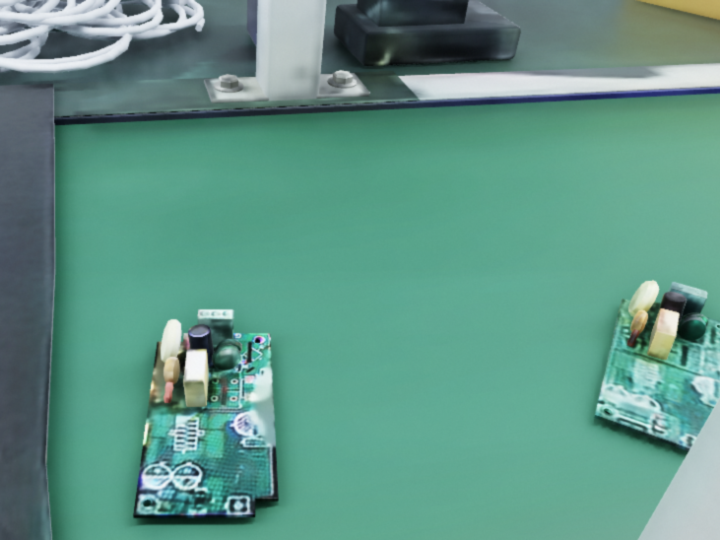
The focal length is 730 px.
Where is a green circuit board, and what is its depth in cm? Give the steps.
Pixel: (222, 428)
Opposite edges: (146, 413), (273, 413)
Apparent size = 273 − 146 = 127 px
Physical size ≈ 4.6 cm
Depth = focal length × physical size / apparent size = 730 × 4.6 / 127 = 26.4 cm
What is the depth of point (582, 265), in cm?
35.6
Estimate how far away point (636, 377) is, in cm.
28.7
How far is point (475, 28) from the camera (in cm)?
55.4
